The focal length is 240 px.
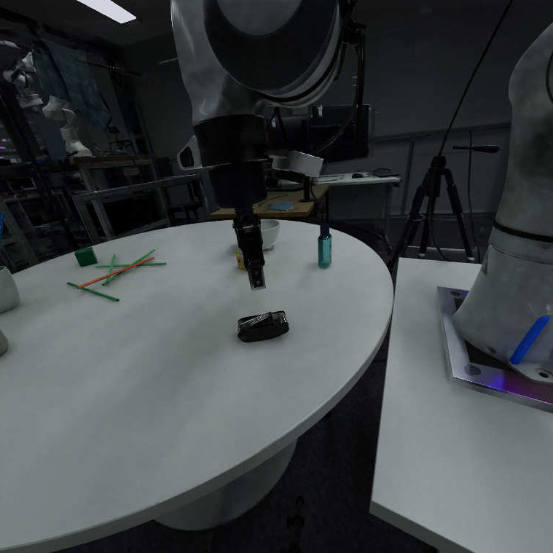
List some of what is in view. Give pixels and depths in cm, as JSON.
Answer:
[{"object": "blue-green bottle", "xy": [326, 245], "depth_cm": 61.7}, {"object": "green cube", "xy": [90, 257], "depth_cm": 83.0}]

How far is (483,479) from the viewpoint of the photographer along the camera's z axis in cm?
22.5

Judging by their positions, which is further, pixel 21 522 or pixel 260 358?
pixel 260 358

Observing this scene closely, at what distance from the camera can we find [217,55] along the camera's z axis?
191mm

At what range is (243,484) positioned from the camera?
33.04 inches

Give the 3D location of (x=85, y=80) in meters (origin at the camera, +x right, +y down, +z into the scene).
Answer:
(-0.936, -0.961, 1.187)

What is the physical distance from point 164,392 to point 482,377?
41.9 centimetres

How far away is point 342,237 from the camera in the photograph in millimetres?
869

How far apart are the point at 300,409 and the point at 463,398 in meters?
0.200

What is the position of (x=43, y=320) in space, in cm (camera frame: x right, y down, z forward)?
(-51.6, 9.9, 53.6)

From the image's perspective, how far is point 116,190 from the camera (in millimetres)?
1734

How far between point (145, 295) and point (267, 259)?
0.342 meters

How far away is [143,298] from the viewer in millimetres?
589

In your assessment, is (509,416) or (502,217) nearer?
(509,416)

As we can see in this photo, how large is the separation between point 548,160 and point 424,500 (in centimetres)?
36.9

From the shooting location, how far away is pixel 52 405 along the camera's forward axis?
1.102 feet

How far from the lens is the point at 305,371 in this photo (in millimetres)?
351

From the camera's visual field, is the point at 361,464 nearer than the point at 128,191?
Yes
